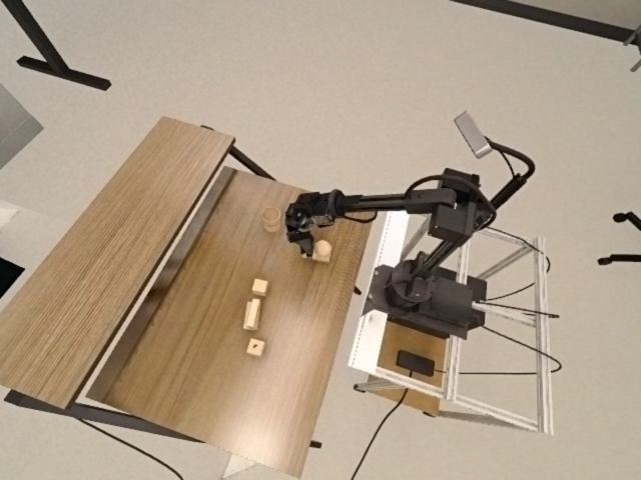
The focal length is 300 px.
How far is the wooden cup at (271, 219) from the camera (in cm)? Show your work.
Physical size ≈ 6.5 cm
Edge pixels: (271, 207), (271, 231)
Size in the image = 231 - 207 = 24 px
Distance from the camera = focal length * physical size / size in the image = 300 * 6.5 / 24 = 81.2 cm
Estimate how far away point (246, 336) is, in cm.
67.3
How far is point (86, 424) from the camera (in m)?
1.16
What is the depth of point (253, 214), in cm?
81.7
